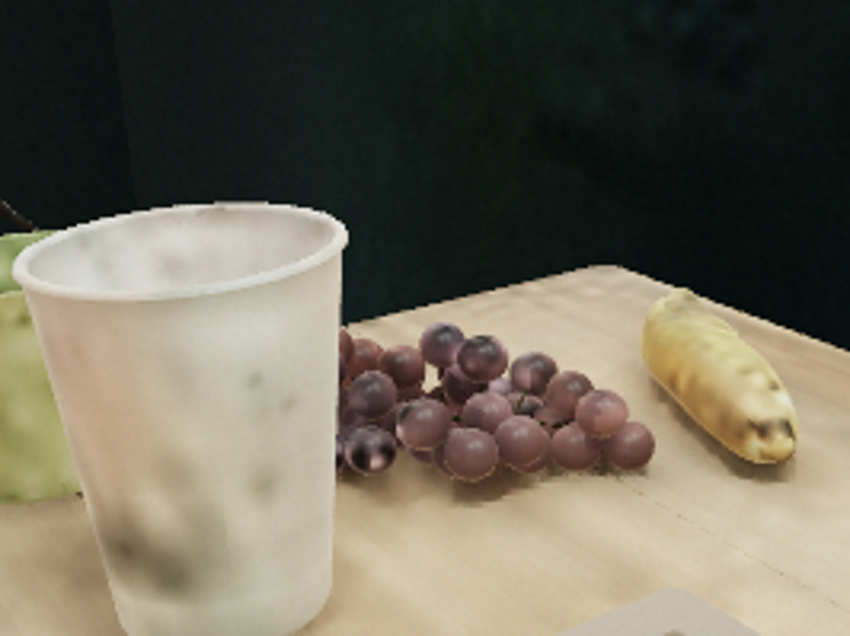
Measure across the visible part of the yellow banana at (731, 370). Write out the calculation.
Real size ≈ 3.2 cm
Opposite edges: (690, 412), (754, 348)
Size in pixels = √((754 − 690)² + (412 − 348)²) = 91 px
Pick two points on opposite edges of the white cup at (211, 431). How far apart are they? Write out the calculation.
Real size ≈ 7.0 cm
Opposite edges: (63, 431), (335, 431)
Size in pixels = 335 − 63 = 272 px
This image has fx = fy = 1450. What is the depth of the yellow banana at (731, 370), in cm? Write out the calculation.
Distance = focal length × real size / size in pixels = 1450 × 3.2 / 91 = 51.0 cm
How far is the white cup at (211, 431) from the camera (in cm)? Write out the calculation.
Distance = focal length × real size / size in pixels = 1450 × 7.0 / 272 = 37.3 cm
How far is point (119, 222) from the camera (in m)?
0.420
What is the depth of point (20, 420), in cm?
47.7
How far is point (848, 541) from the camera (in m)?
0.446
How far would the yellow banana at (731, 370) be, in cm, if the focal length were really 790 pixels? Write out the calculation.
Distance = focal length × real size / size in pixels = 790 × 3.2 / 91 = 27.8 cm
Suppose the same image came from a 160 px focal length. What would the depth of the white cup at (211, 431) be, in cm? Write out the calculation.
Distance = focal length × real size / size in pixels = 160 × 7.0 / 272 = 4.1 cm
